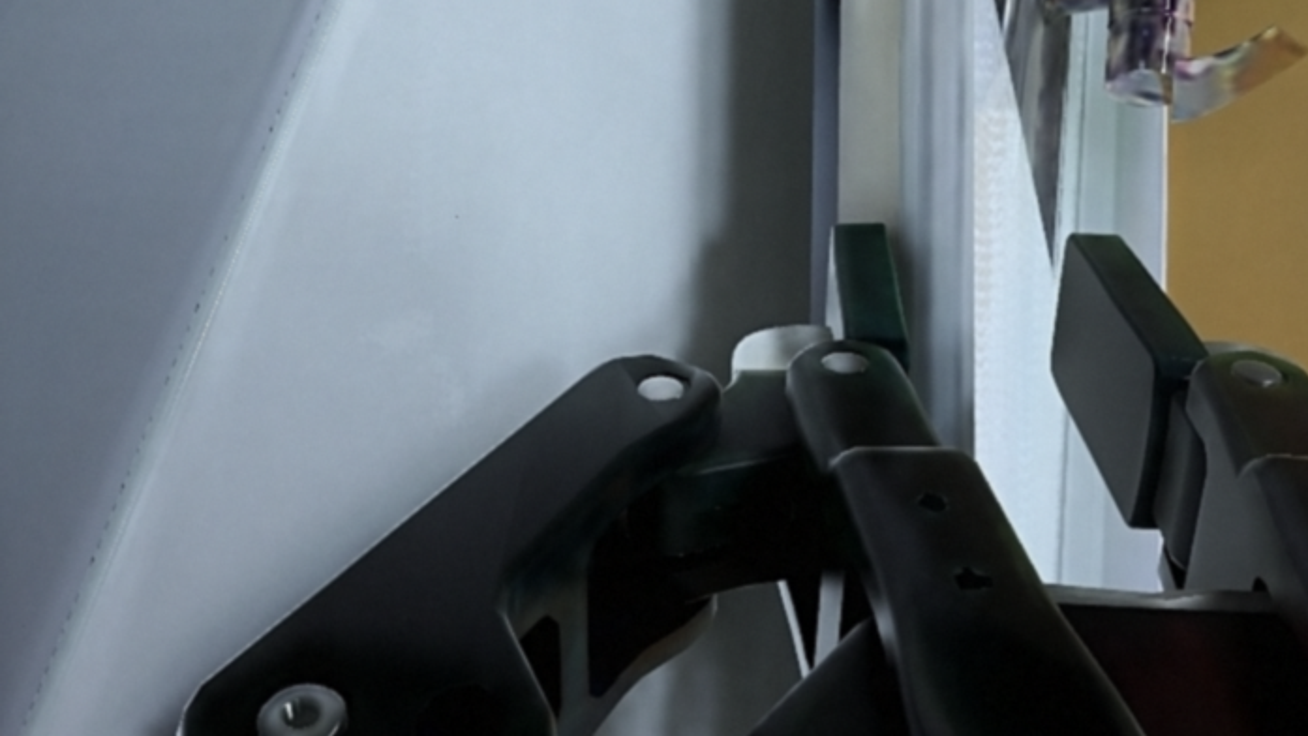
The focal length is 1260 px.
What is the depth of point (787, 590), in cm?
12.7
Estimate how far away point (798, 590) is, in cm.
12.6
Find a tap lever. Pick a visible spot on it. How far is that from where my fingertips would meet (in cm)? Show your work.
Where the fingertips would meet: pixel (966, 284), depth ≈ 17.1 cm
Tap lever: pixel (1192, 100), depth ≈ 63.3 cm
Forward = object depth - fingertip depth = 63.3 - 17.1 = 46.2 cm
Right of the fingertips ≈ 20.4 cm
Down from the fingertips ≈ -6.1 cm
Total distance = sqrt(forward^2 + right^2 + down^2) = sqrt(46.2^2 + 20.4^2 + (-6.1)^2) = 50.9 cm
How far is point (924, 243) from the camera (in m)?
0.159
